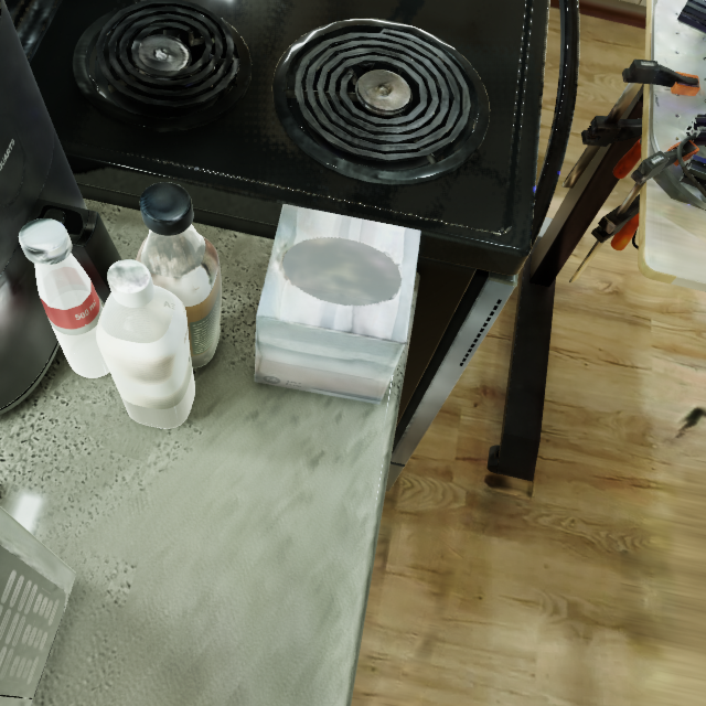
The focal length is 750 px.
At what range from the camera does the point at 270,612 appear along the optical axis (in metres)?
0.609

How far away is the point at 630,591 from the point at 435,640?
421 mm

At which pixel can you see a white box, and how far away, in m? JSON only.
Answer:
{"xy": [317, 277], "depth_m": 0.606}

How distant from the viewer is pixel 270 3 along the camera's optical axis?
2.765ft

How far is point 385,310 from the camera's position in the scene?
1.957 feet

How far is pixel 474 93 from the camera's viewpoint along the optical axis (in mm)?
818

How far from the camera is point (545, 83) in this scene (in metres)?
2.127

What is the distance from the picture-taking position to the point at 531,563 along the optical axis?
151.9 cm

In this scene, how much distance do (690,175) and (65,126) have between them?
2.316 feet

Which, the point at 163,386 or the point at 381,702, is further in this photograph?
the point at 381,702

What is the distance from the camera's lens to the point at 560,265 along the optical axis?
5.321 feet

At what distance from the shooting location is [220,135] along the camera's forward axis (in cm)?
75.1

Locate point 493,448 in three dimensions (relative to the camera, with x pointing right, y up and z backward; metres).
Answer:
(0.296, -0.201, -1.574)

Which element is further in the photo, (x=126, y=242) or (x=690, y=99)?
(x=690, y=99)

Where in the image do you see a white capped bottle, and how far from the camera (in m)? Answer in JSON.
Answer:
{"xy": [137, 345], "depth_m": 0.519}

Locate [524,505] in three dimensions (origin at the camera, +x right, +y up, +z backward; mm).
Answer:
(360, -320, -1570)

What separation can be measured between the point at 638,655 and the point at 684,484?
38.8 centimetres

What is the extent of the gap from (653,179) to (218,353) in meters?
0.594

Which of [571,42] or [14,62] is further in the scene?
[571,42]
